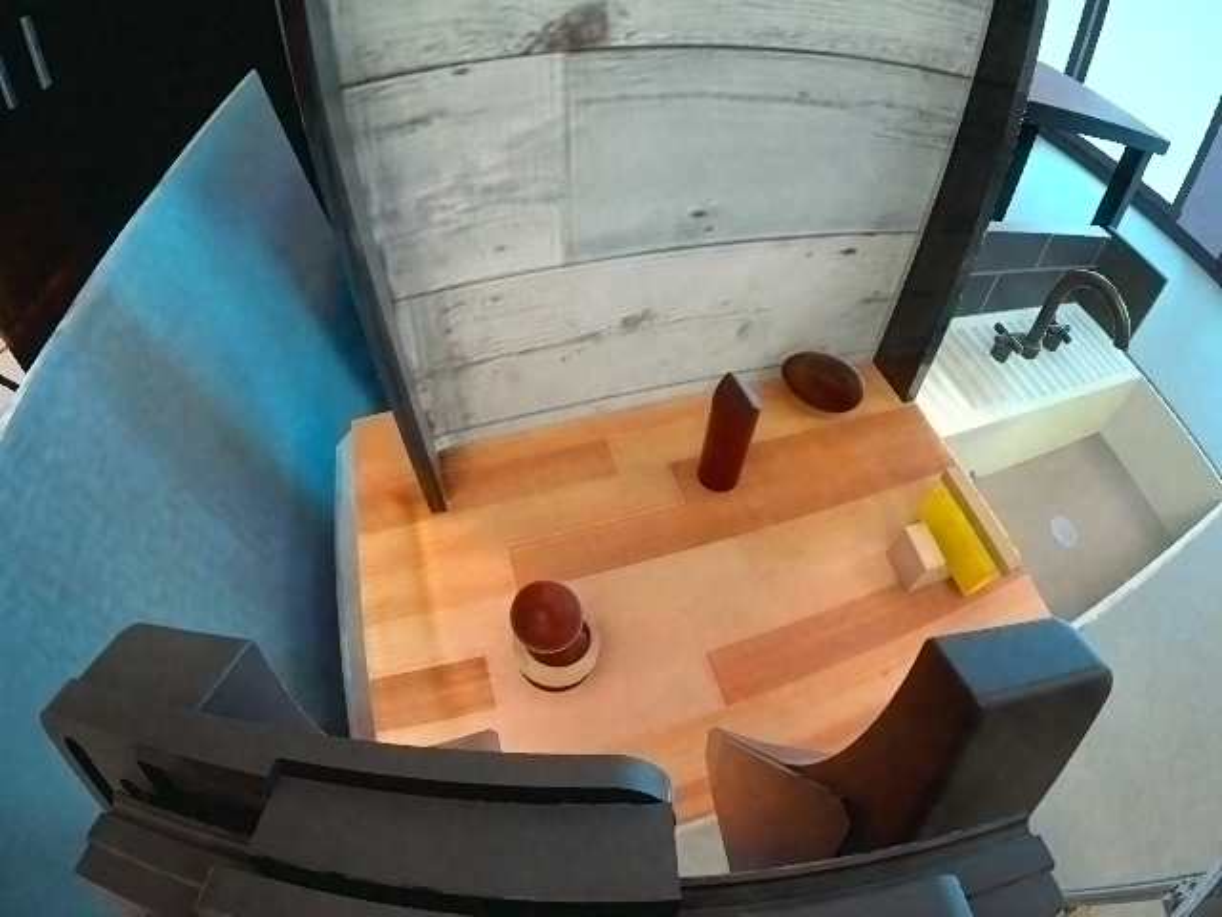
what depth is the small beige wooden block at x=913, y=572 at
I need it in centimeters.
Approximately 29.5 centimeters.
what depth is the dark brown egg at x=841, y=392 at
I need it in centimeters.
Approximately 36.0 centimeters.
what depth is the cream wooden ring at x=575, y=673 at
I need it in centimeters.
Approximately 25.7 centimeters.
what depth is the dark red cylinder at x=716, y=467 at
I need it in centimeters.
Approximately 33.0 centimeters.
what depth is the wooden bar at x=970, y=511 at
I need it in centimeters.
Approximately 28.1 centimeters.
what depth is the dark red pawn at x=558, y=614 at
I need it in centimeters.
Approximately 22.8 centimeters.
